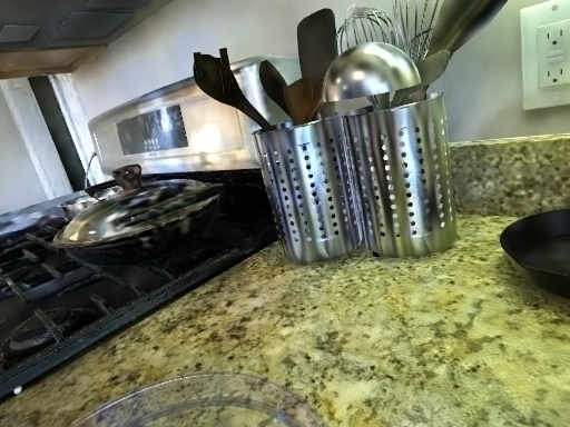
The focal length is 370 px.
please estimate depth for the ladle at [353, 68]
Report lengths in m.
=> 0.303
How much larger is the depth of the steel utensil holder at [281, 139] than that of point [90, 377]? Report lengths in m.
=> 0.078
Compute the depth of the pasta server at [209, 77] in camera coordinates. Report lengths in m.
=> 0.507
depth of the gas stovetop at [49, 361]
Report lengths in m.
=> 0.391
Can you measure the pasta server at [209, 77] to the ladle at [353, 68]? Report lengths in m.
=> 0.268
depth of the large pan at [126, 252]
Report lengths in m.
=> 0.512
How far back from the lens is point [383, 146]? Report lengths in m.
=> 0.417
